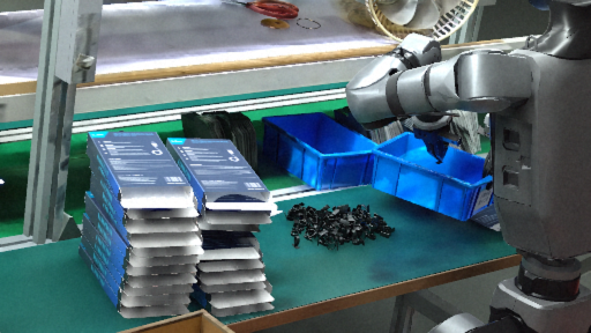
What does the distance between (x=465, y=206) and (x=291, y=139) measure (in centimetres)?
33.1

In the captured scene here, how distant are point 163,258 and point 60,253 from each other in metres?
0.221

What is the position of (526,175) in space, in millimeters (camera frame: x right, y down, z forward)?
(316, 12, 2122)

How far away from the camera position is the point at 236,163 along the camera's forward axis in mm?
2145

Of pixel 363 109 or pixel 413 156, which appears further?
pixel 413 156

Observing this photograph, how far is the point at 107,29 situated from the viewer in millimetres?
2391

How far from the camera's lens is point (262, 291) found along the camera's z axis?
2112 millimetres

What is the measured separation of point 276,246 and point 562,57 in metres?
0.515

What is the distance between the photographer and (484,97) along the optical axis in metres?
2.059

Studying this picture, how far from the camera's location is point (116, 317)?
6.601 feet

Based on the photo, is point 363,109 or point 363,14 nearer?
point 363,109

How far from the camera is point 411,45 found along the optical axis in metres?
2.284

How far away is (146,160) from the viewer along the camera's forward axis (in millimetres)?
2026

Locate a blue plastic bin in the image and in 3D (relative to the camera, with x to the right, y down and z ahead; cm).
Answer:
[299,134], at (0.7, -5.5, 268.3)

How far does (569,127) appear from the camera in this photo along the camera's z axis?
6.856 ft

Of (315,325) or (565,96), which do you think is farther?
(315,325)

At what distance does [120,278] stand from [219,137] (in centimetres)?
51.5

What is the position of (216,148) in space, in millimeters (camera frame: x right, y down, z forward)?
(-111, -25, 2178)
